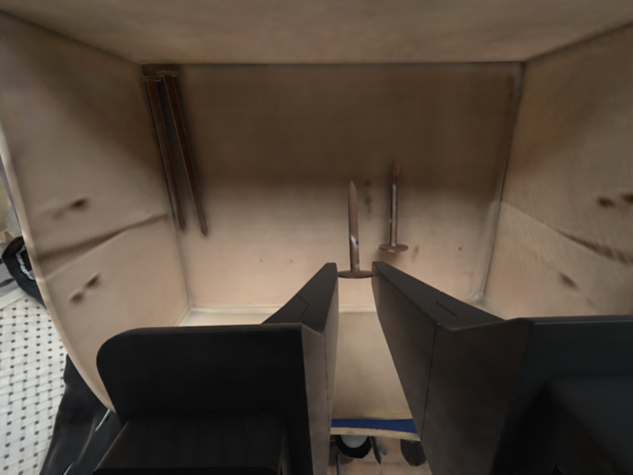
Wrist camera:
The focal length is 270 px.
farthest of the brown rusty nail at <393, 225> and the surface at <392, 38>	brown rusty nail at <393, 225>
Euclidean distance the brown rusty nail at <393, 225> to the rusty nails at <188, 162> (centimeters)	10.5
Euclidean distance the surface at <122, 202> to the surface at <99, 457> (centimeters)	49.7
